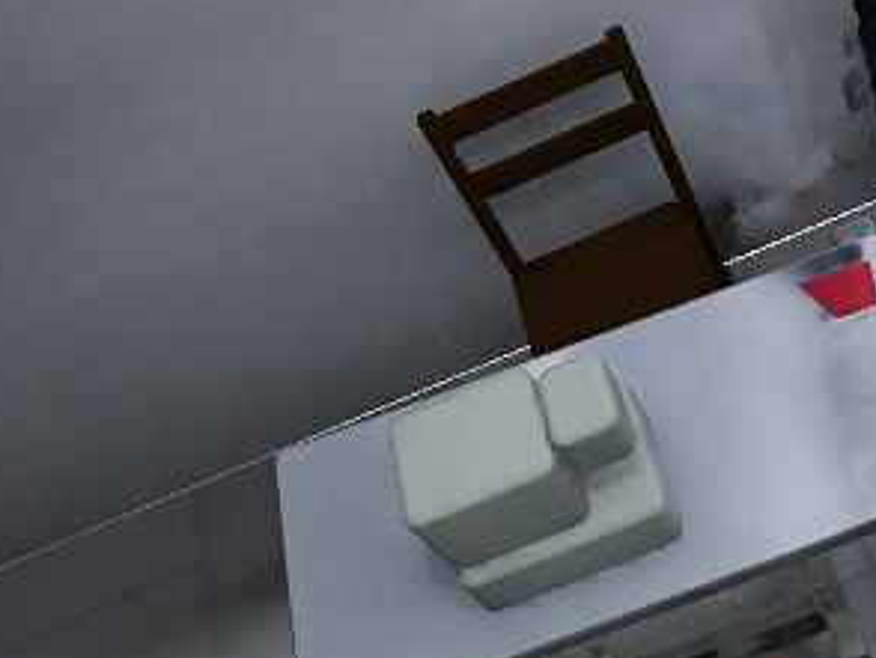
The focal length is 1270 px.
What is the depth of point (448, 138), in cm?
236.7
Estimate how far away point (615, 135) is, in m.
2.438
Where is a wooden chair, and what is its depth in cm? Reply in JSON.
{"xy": [630, 272], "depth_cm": 254.7}
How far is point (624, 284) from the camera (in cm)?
253.6
